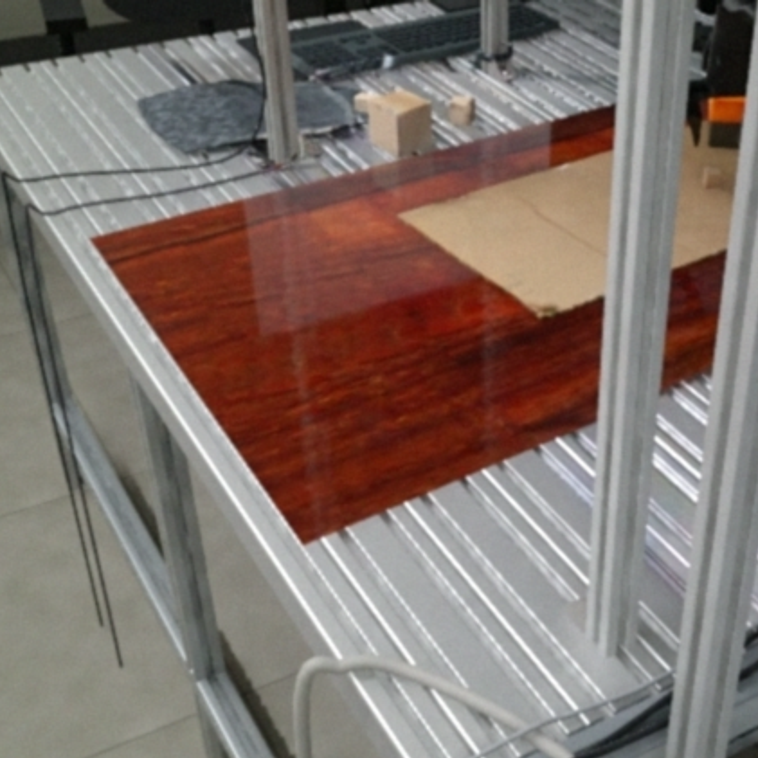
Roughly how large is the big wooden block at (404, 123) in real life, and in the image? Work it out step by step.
Real span ≈ 8.3 cm
Edges: (369, 123), (432, 123)
Apparent span = 432 - 369 = 63 px
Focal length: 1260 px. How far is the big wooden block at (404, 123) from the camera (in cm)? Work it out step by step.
Distance = focal length * real span / apparent span = 1260 * 8.3 / 63 = 166.0 cm
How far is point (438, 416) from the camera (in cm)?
118.9
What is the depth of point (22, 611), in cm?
200.6
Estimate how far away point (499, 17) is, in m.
1.868
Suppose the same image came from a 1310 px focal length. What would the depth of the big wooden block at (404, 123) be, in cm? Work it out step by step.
Distance = focal length * real span / apparent span = 1310 * 8.3 / 63 = 172.6 cm
